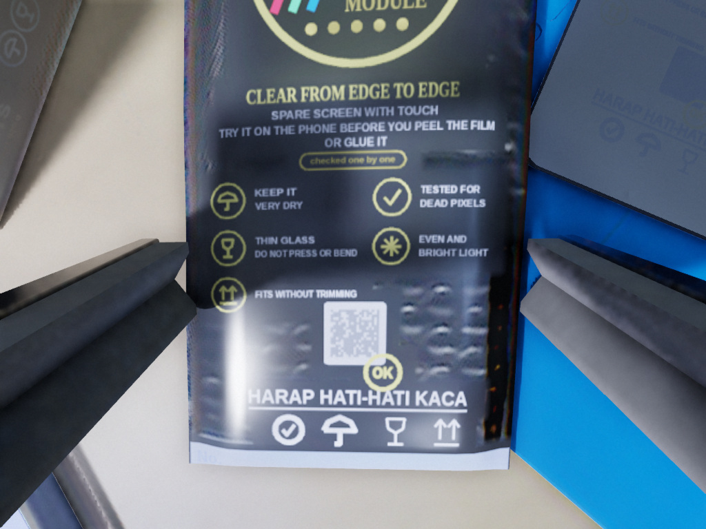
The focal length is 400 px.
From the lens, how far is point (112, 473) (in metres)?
0.117

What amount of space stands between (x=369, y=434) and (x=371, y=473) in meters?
0.021

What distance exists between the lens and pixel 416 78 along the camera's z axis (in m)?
0.098

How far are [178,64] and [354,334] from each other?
8.9cm

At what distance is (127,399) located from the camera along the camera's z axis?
0.116m

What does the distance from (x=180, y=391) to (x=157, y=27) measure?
0.103m

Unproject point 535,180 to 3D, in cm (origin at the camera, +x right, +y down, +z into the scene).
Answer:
(5.0, -2.3, 11.0)

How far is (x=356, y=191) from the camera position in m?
0.100

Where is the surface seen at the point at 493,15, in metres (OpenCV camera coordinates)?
(0.033, -0.059, 0.096)

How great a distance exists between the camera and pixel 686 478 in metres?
0.113

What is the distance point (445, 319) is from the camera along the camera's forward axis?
10.2cm

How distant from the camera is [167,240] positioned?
11.5cm

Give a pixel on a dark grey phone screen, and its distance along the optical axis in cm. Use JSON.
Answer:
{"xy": [582, 187], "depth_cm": 10.7}

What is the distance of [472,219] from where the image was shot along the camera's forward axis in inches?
3.93

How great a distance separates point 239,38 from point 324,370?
0.085 metres
